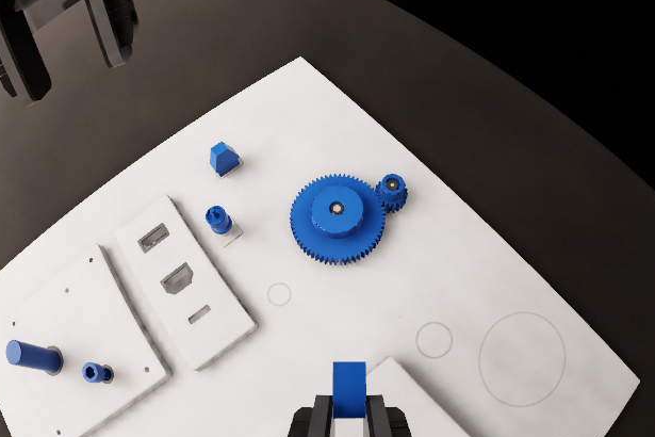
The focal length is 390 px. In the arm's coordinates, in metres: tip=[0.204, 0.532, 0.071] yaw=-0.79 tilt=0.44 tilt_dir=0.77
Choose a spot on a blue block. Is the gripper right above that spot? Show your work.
Blue block: pixel (229, 161)
Spot straight below the gripper: (348, 409)
Error right in the picture ≈ -0.083 m
Error up in the picture ≈ 0.160 m
Picture right, in the arm's axes = (cos(yaw), sin(yaw)) = (cos(-0.79), sin(-0.79)) = (0.704, -0.710)
Picture up, in the arm's axes = (-sin(yaw), cos(yaw)) = (0.710, 0.704)
Move = error right · picture right + error up · picture up = -0.083 · (0.704, -0.710) + 0.160 · (0.710, 0.704) = (0.055, 0.172) m
Goal = tip + move = (0.204, 0.532) + (0.055, 0.172) = (0.259, 0.704) m
Length of the move = √(0.055² + 0.172²) = 0.181 m
Lined up (within 0.02 m)? 0.181 ≥ 0.02, so no
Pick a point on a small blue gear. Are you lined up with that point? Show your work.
Small blue gear: pixel (395, 196)
Spot straight below the gripper: (348, 409)
Error right in the picture ≈ 0.031 m
Error up in the picture ≈ 0.130 m
Picture right, in the arm's axes = (cos(yaw), sin(yaw)) = (cos(-0.79), sin(-0.79)) = (0.704, -0.710)
Picture up, in the arm's axes = (-sin(yaw), cos(yaw)) = (0.710, 0.704)
Move = error right · picture right + error up · picture up = 0.031 · (0.704, -0.710) + 0.130 · (0.710, 0.704) = (0.114, 0.070) m
Goal = tip + move = (0.204, 0.532) + (0.114, 0.070) = (0.318, 0.602) m
Length of the move = √(0.114² + 0.070²) = 0.134 m
Lined up (within 0.02 m)? 0.134 ≥ 0.02, so no
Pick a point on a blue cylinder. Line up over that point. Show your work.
Blue cylinder: pixel (23, 351)
Spot straight below the gripper: (348, 409)
Error right in the picture ≈ -0.196 m
Error up in the picture ≈ 0.007 m
Picture right, in the arm's axes = (cos(yaw), sin(yaw)) = (cos(-0.79), sin(-0.79)) = (0.704, -0.710)
Picture up, in the arm's axes = (-sin(yaw), cos(yaw)) = (0.710, 0.704)
Move = error right · picture right + error up · picture up = -0.196 · (0.704, -0.710) + 0.007 · (0.710, 0.704) = (-0.133, 0.144) m
Goal = tip + move = (0.204, 0.532) + (-0.133, 0.144) = (0.071, 0.676) m
Length of the move = √((-0.133)² + 0.144²) = 0.196 m
Lined up already (within 0.02 m)? 0.196 ≥ 0.02, so no
